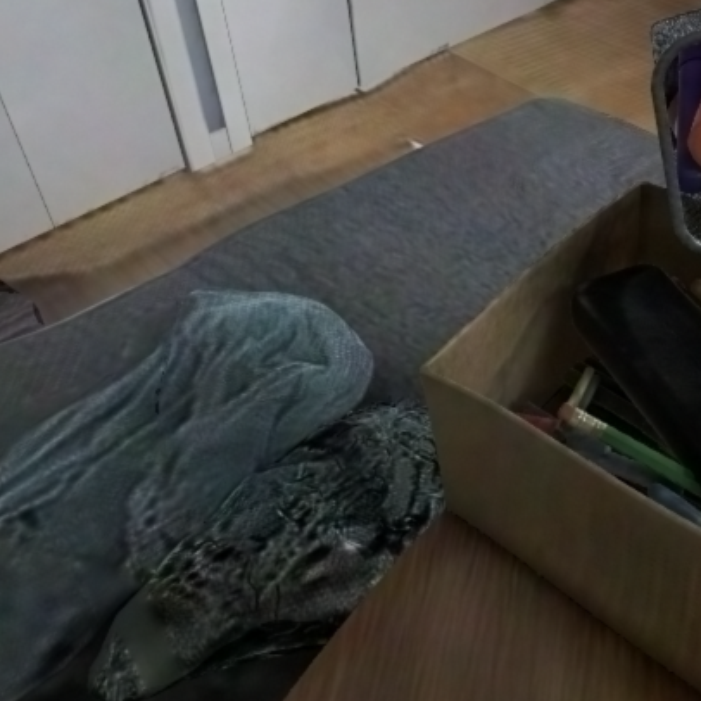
closest between the mesh pen bin located at [665, 52] and the surface at [527, 195] = the mesh pen bin located at [665, 52]
closer one (the surface at [16, 106], the surface at [366, 618]) = the surface at [366, 618]
nearest pick (the surface at [467, 256], the surface at [102, 31]) = the surface at [467, 256]
the surface at [332, 246] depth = 146 centimeters
the surface at [524, 599] depth estimate = 47 centimeters
point-to-point distance the surface at [524, 599]–the mesh pen bin located at [665, 52] = 27 centimeters
